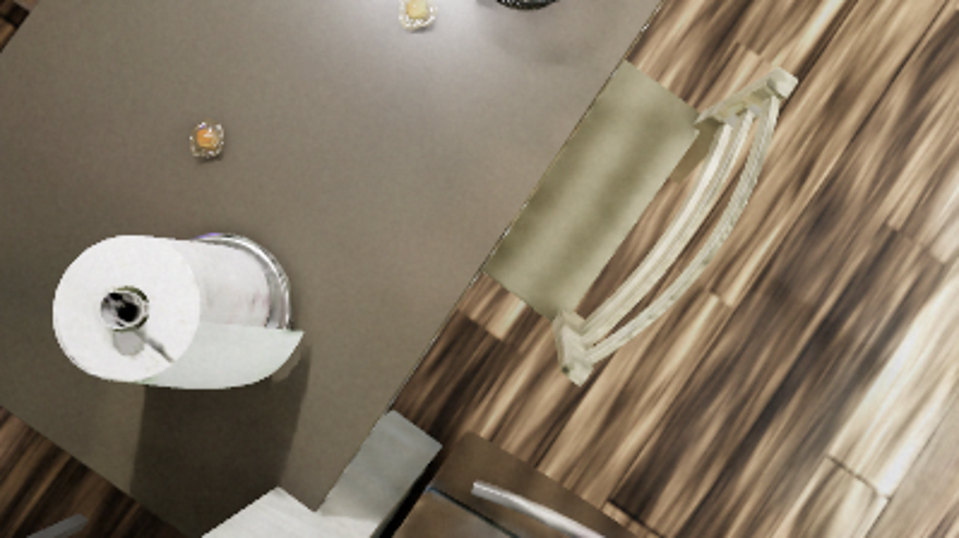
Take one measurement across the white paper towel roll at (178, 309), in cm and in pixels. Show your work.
True size ≈ 14.5 cm
Edges: (170, 386), (186, 240)
Size in the image = √((186 - 170)² + (386 - 240)²) = 147 px
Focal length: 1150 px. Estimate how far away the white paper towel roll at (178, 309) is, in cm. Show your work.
Distance = focal length × true size / size in the image = 1150 × 14.5 / 147 = 113.4 cm
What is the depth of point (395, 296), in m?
1.387
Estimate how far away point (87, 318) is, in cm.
108.2
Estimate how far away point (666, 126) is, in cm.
170.4
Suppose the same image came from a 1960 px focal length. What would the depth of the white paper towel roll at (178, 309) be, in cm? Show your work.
Distance = focal length × true size / size in the image = 1960 × 14.5 / 147 = 193.3 cm
